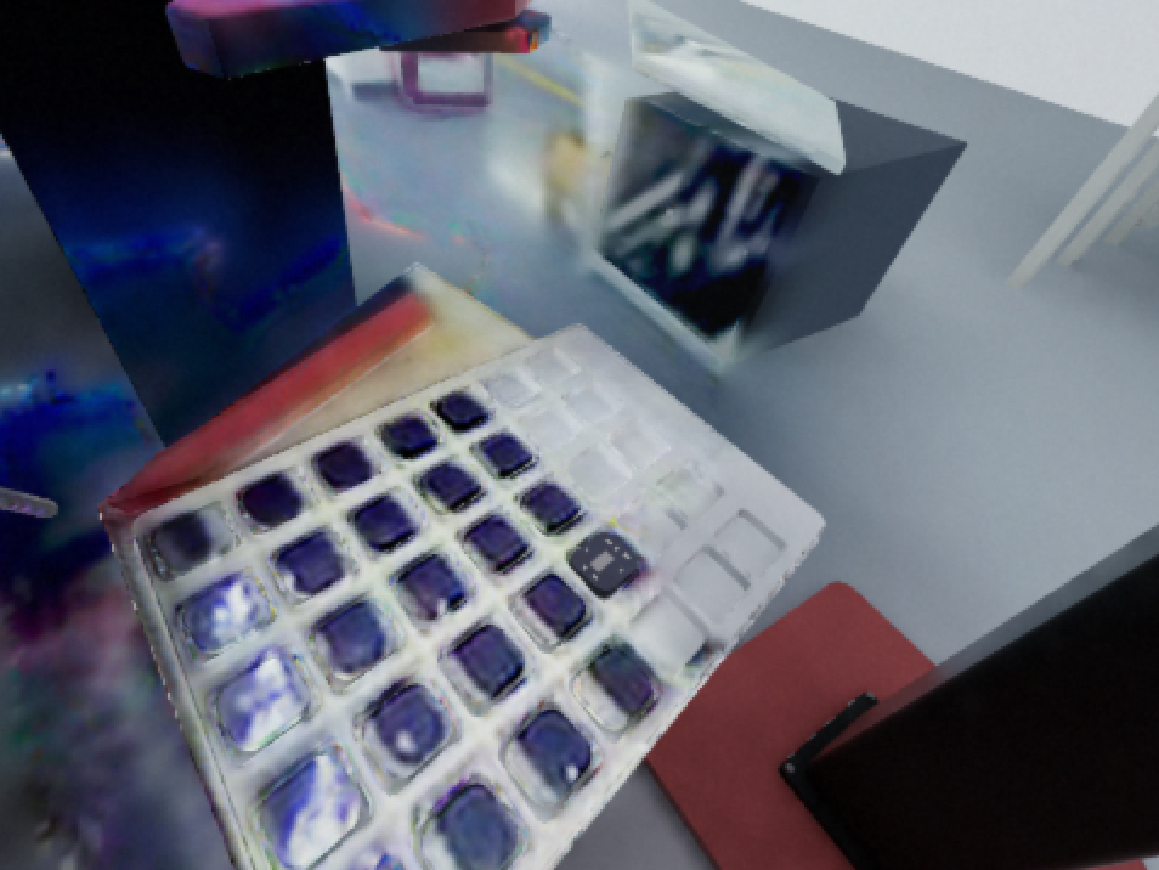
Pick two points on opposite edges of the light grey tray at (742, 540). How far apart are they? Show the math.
Physical span ≈ 47.1 cm
Opposite edges: (206, 754), (794, 495)
Span in the image = sqrt((794 - 206)^2 + (754 - 495)^2) = 643 px
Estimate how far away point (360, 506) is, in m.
0.44
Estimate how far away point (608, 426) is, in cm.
54.6
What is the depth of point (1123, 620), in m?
0.39
